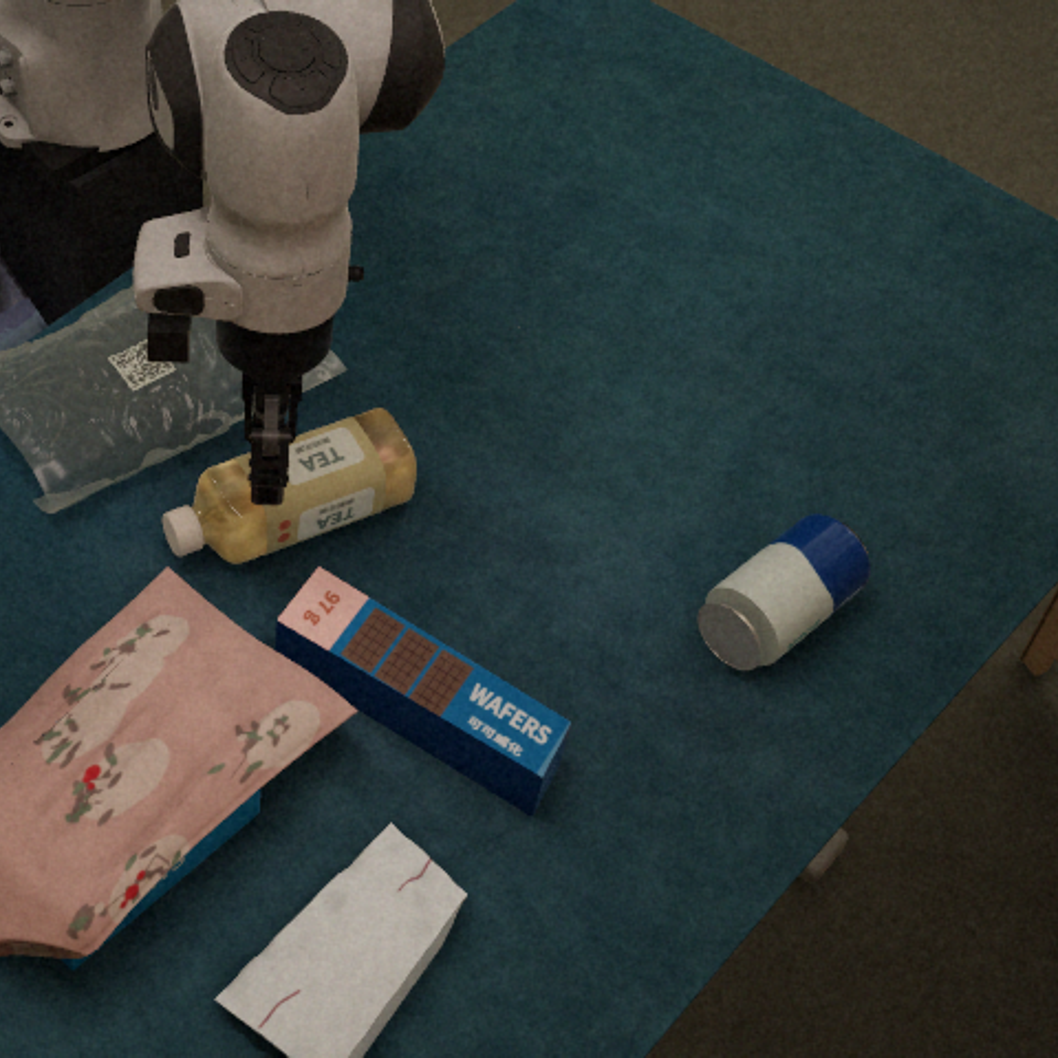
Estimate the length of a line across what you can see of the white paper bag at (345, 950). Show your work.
True span ≈ 8.3 cm
Edges: (302, 910), (400, 1001)
Span in the image = sqrt((400 - 302)^2 + (1001 - 910)^2) = 134 px
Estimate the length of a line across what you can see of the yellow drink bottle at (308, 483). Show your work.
True span ≈ 16.4 cm
Edges: (200, 524), (412, 446)
Span in the image = sqrt((412 - 200)^2 + (524 - 446)^2) = 226 px
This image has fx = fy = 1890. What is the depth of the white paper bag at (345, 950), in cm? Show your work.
Depth = focal length * true span / span in the image = 1890 * 8.3 / 134 = 117.1 cm
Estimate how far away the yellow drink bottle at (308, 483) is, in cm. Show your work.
Depth = focal length * true span / span in the image = 1890 * 16.4 / 226 = 137.2 cm
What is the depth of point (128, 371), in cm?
141.5
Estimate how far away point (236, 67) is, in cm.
103.6
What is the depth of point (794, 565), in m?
1.305
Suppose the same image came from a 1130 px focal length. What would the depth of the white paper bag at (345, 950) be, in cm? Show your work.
Depth = focal length * true span / span in the image = 1130 * 8.3 / 134 = 70.0 cm
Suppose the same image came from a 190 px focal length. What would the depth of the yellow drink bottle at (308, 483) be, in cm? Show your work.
Depth = focal length * true span / span in the image = 190 * 16.4 / 226 = 13.8 cm
